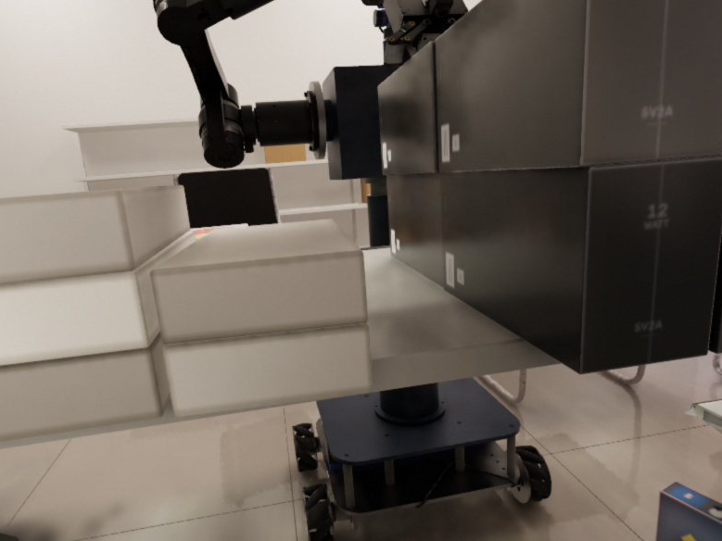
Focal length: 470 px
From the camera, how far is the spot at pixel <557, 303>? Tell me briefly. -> 24.8 centimeters.
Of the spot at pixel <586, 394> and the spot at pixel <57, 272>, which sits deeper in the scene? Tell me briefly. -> The spot at pixel <586, 394> sits farther back.
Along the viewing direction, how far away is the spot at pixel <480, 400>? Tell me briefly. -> Close to 128.3 centimeters.
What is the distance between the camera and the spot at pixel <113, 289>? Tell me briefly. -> Around 20.2 centimeters.
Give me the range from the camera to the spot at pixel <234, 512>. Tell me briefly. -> 127.7 centimeters, roughly.
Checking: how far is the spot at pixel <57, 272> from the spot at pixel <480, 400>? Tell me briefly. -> 122.9 centimeters
